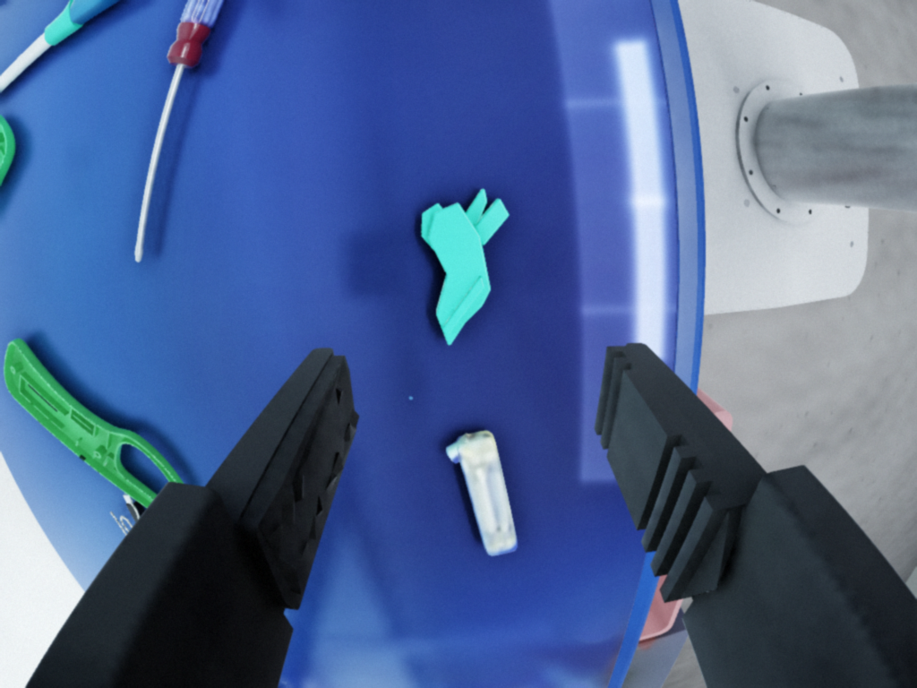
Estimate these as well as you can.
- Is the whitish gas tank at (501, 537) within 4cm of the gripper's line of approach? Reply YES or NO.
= NO
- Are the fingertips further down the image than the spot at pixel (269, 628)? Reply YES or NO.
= NO
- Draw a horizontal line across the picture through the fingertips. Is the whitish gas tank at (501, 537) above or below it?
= below
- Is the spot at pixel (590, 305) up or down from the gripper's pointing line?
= down
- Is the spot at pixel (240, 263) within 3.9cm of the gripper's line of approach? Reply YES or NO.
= NO
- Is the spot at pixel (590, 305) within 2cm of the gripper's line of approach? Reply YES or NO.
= NO
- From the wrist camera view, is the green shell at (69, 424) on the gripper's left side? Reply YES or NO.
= YES
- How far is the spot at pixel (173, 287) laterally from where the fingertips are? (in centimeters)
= 11.3 left
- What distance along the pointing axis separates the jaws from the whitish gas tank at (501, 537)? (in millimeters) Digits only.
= 57
